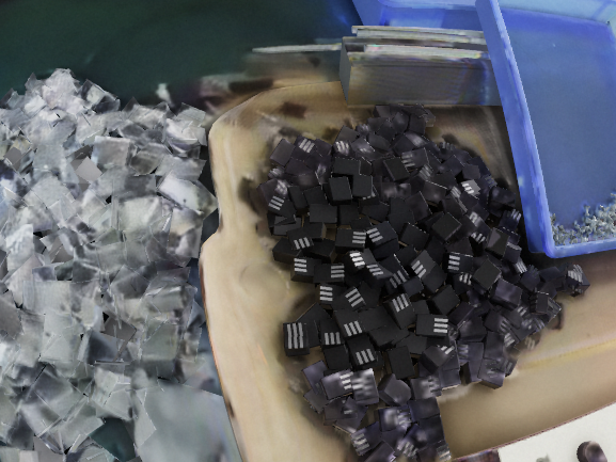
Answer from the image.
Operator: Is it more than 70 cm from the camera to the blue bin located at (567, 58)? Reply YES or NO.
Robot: NO
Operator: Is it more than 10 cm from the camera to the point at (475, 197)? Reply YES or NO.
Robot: YES
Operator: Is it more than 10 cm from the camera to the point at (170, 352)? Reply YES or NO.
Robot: YES
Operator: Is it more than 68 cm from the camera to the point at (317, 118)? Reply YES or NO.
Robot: NO
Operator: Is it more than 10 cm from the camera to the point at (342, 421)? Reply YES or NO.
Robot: YES
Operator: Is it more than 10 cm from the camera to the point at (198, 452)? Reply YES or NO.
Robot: YES
